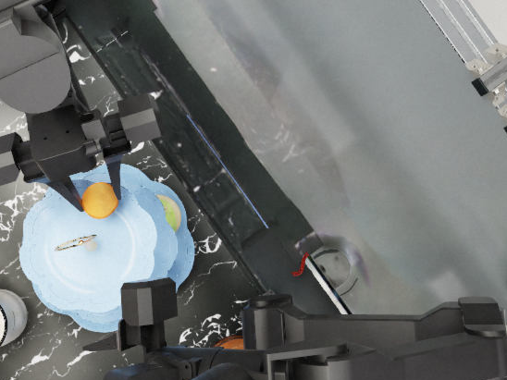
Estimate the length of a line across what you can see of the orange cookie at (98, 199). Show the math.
Real size ≈ 4.1 cm
Opposite edges: (92, 184), (105, 217)
Size in pixels = sqrt((105 - 92)^2 + (217 - 184)^2) = 35 px
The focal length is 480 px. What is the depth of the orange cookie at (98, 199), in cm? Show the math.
Distance from the camera = focal length * real size / size in pixels = 480 * 4.1 / 35 = 56.2 cm
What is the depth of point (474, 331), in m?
0.461
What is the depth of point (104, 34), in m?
0.792
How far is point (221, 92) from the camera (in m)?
0.799
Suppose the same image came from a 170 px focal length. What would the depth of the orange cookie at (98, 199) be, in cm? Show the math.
Distance from the camera = focal length * real size / size in pixels = 170 * 4.1 / 35 = 19.9 cm
